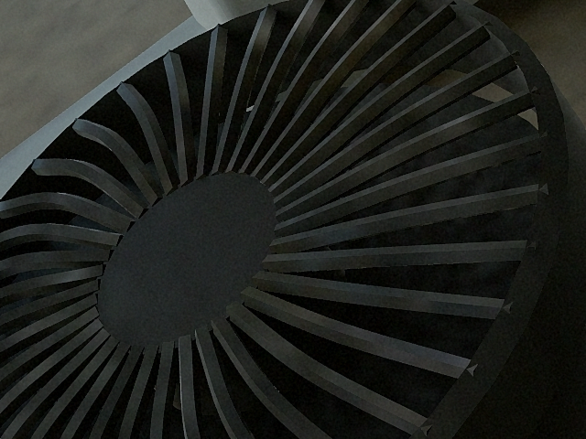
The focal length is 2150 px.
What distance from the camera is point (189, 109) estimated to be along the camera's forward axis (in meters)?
0.600

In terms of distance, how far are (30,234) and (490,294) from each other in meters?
0.137

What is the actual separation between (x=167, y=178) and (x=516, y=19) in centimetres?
19.1

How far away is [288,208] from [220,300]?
0.030 m

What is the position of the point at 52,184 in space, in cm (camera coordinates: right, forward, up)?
(-7.2, 64.4, 1.1)

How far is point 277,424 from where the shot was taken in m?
0.546

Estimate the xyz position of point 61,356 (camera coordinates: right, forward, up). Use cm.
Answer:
(-6.0, 55.9, -3.6)

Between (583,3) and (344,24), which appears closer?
(344,24)

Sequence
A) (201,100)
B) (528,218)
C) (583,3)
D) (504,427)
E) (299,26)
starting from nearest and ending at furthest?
(504,427), (528,218), (299,26), (201,100), (583,3)

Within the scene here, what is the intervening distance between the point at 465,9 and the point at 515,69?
0.030 meters

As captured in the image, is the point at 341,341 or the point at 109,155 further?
the point at 109,155

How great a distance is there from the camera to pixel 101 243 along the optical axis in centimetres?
58.2

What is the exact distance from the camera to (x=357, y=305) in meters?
0.566

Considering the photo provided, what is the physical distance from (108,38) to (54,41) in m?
0.028

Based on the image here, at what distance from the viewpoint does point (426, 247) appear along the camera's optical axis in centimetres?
51.2

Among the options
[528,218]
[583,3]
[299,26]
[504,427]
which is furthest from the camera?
[583,3]

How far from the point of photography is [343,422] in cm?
53.6

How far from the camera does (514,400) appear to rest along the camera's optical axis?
49.4 centimetres

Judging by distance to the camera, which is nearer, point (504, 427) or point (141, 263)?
point (504, 427)

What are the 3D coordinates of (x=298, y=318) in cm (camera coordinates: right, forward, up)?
(0.1, 51.7, -2.4)

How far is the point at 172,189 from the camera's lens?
579mm

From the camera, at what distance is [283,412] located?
50.1cm

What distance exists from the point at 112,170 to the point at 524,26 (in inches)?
6.26
